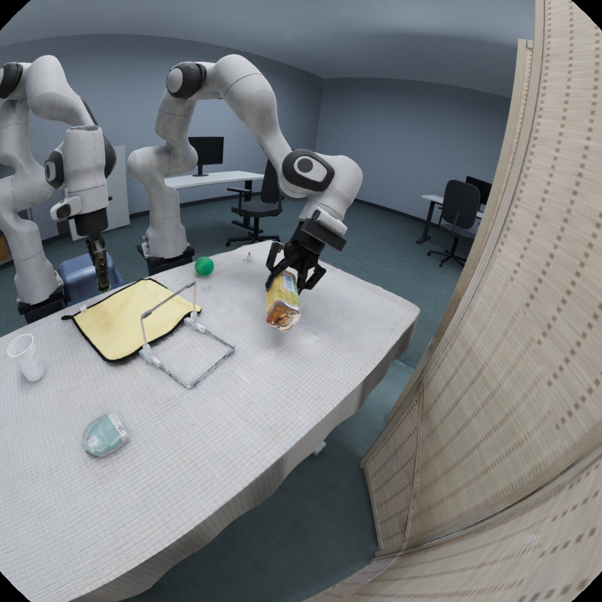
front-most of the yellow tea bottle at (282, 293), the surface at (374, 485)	the yellow tea bottle at (282, 293)
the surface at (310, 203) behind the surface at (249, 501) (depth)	209 millimeters
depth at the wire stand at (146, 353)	495 millimeters
